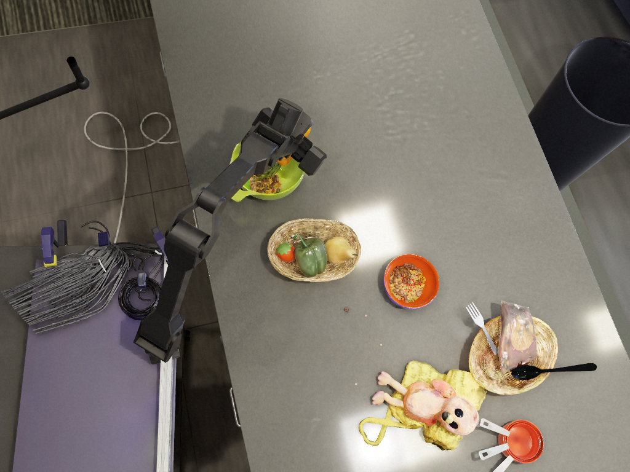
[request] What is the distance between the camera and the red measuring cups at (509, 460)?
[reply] 1.34 m
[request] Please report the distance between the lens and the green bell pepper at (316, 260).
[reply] 1.43 m
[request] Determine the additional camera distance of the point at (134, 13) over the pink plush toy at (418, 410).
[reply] 1.51 m
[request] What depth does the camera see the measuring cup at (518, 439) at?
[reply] 1.38 m
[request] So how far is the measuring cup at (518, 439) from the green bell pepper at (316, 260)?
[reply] 0.62 m
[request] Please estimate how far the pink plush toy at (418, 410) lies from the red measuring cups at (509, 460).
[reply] 0.24 m
